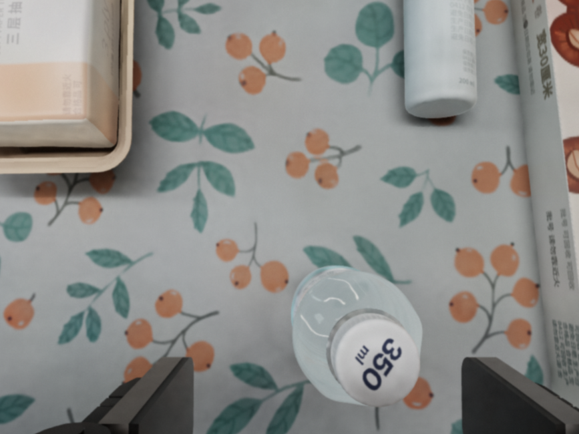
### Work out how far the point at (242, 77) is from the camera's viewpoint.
330 mm

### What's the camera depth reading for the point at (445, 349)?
311 mm

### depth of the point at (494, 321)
313 mm

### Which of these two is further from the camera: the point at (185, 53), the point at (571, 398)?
the point at (185, 53)

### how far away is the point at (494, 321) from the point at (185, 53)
303 mm

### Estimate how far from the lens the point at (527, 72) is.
314 mm

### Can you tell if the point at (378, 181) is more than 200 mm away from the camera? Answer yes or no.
yes

